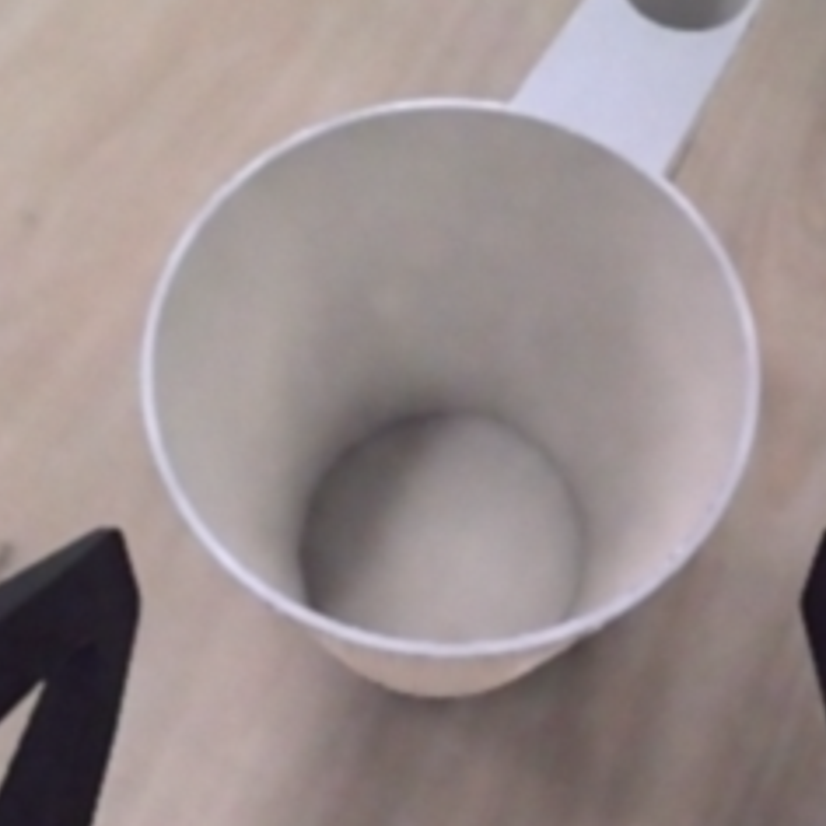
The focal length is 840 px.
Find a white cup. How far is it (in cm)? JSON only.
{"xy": [470, 442], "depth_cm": 19.9}
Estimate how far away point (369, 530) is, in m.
0.192
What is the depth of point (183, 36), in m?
0.242
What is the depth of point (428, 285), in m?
0.151
